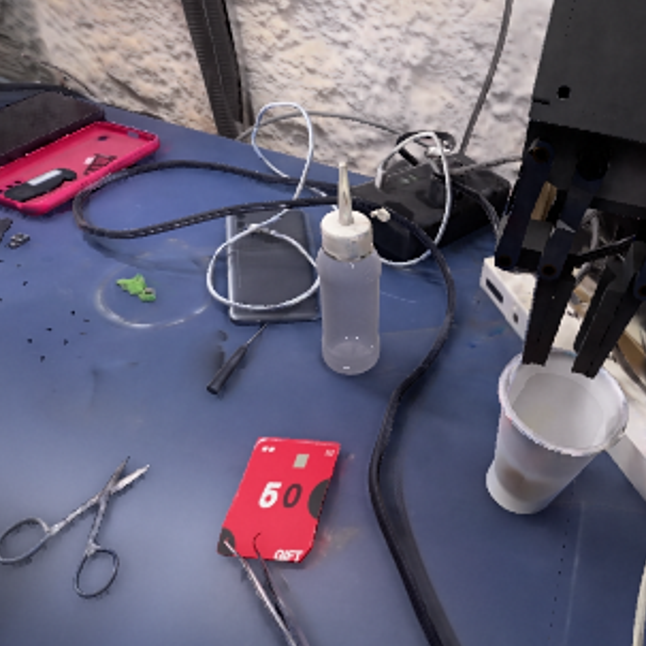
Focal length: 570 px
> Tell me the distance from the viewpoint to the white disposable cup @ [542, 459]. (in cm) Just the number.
28.7
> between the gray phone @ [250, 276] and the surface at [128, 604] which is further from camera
gray phone @ [250, 276]
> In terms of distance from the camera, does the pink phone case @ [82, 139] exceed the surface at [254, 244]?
Yep.
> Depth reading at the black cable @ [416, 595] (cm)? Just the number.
29.6
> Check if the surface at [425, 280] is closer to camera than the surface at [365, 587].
Nope.
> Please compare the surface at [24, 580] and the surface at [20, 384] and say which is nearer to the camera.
surface at [24, 580]
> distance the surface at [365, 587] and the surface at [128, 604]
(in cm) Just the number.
12.5
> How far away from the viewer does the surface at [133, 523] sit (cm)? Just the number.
35.1
